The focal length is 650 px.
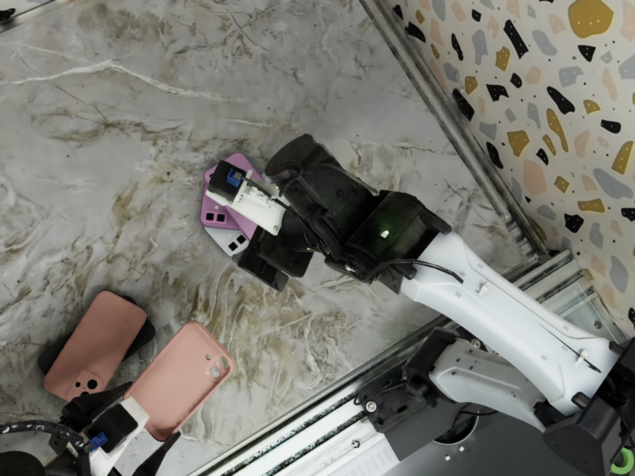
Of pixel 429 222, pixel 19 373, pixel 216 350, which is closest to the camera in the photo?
pixel 429 222

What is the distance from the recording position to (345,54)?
1.072 m

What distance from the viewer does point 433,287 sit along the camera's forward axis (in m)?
0.562

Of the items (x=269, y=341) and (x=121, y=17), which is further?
(x=121, y=17)

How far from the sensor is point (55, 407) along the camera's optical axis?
888 mm

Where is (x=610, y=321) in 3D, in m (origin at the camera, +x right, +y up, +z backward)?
(0.460, -0.132, -1.027)

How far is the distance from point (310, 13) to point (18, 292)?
24.70 inches

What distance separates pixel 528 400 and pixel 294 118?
0.580 meters

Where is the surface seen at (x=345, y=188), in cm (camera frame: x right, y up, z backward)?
(2.6, 4.6, -61.1)

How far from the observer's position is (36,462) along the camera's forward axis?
58.7 centimetres

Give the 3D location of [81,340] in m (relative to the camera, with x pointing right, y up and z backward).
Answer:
(-0.318, -0.138, -0.882)

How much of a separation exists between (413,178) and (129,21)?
51.5 cm

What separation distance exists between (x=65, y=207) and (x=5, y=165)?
109mm

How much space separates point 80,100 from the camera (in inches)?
39.08

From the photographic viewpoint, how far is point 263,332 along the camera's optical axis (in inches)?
37.36

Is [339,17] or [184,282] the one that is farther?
[339,17]

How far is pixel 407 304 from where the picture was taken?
0.988 metres

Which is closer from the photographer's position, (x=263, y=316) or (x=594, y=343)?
(x=594, y=343)

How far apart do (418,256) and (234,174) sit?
20.8 cm

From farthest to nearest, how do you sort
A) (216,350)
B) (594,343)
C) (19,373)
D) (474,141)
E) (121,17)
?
(474,141) > (121,17) > (19,373) > (216,350) > (594,343)

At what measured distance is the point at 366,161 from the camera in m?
1.033

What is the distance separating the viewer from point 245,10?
106.6 centimetres

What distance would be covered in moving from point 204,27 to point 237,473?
0.683 m
